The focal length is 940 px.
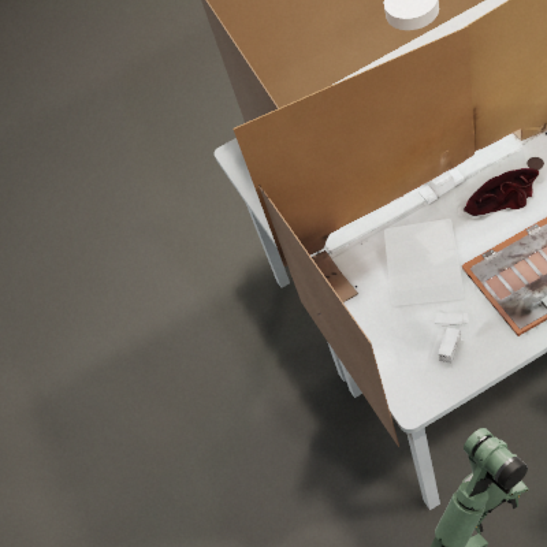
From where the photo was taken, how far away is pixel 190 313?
3692 millimetres

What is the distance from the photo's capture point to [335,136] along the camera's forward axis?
8.060 feet

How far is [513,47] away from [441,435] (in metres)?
1.316

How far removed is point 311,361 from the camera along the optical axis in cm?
344.3

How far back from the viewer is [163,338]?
365.4 centimetres

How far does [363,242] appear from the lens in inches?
108.91

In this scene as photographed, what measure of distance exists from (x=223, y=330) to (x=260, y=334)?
0.152 meters

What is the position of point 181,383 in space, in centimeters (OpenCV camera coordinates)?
(-34.8, 41.6, 351.7)

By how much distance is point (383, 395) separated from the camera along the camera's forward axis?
7.725ft

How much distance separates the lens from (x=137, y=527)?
3219 mm

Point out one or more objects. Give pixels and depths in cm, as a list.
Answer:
- dark red towel [483, 201]: 272.6 cm
- rectangular board [532, 305]: 250.3 cm

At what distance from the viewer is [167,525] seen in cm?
319.6

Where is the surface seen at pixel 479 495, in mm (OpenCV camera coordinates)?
(368, 397, 1643)
